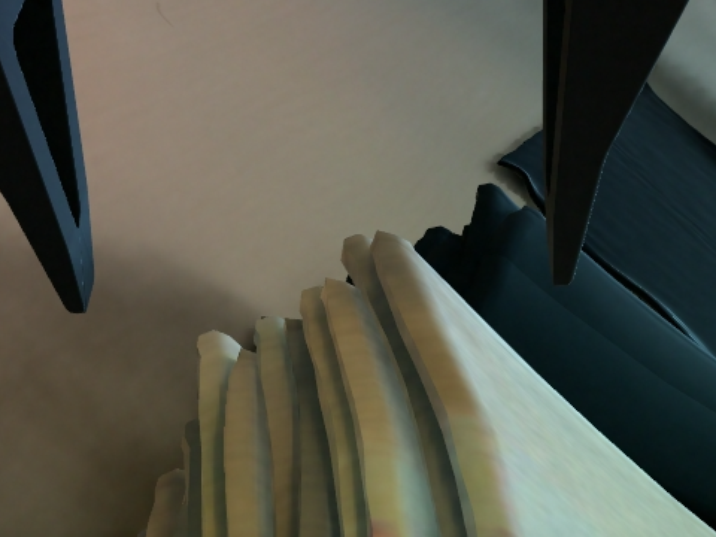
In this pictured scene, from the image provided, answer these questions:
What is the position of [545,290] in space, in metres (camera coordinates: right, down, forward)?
(0.053, 0.006, 0.583)

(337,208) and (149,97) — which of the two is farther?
(337,208)

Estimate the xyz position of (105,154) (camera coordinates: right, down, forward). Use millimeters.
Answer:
(-81, -36, 650)

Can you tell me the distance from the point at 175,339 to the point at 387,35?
37.0cm

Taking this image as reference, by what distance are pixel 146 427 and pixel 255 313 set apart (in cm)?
10.1

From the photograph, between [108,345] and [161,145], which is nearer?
[108,345]

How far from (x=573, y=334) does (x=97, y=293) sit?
0.446 feet

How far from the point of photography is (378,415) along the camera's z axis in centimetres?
36.2

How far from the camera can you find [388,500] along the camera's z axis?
1.110 feet

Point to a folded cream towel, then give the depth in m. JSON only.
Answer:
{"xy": [461, 418], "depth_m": 0.354}

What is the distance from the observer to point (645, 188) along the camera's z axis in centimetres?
103.5

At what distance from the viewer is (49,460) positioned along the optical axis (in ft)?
1.668

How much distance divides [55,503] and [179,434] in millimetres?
69

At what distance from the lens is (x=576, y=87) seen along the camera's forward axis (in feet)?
1.074

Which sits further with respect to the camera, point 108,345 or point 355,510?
point 108,345

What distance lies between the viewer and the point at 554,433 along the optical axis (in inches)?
15.48

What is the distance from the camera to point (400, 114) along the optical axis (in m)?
0.873

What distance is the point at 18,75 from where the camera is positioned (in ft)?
1.091
